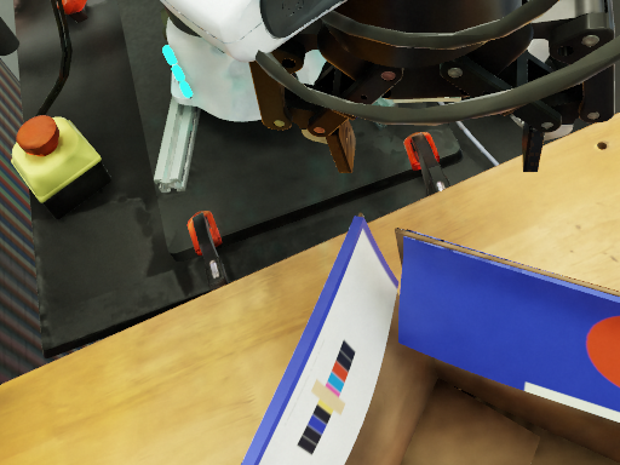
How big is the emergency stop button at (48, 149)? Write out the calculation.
Physical size ≈ 10.4 cm
Opposite edges: (27, 121), (85, 200)
Size in the image = √((85 - 27)² + (200 - 121)²) = 98 px
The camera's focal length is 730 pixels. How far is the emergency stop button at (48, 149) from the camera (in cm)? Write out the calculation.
Depth = focal length · physical size / size in the image = 730 · 10.4 / 98 = 77.5 cm
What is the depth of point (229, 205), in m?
0.747
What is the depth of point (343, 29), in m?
0.227
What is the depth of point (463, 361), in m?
0.364
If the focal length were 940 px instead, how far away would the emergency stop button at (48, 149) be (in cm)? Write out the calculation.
Depth = focal length · physical size / size in the image = 940 · 10.4 / 98 = 99.8 cm
